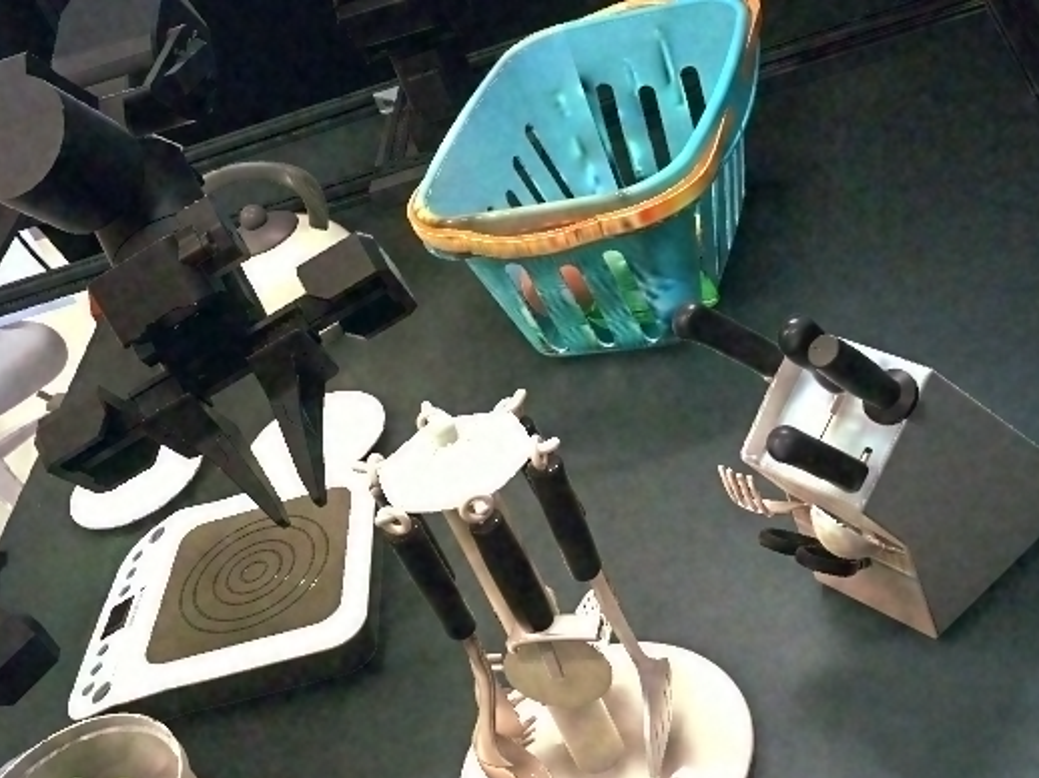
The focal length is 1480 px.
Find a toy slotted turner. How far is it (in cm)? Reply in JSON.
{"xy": [654, 720], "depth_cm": 62.1}
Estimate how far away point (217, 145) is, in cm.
135.5
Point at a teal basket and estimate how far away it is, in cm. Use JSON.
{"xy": [572, 117], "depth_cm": 102.5}
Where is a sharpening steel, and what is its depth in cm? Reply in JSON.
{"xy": [879, 396], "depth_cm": 58.3}
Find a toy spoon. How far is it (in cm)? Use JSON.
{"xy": [851, 546], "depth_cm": 59.8}
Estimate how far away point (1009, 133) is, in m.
0.954
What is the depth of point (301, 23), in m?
1.321
